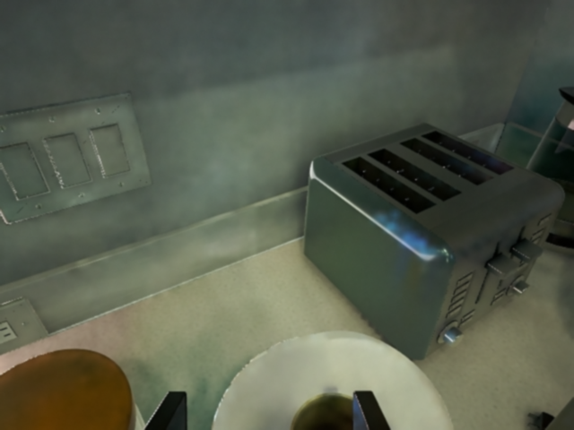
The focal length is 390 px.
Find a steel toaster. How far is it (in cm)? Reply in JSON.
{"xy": [402, 202], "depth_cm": 51.3}
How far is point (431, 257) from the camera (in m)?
0.414
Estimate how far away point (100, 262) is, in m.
0.526
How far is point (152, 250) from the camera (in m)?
0.560
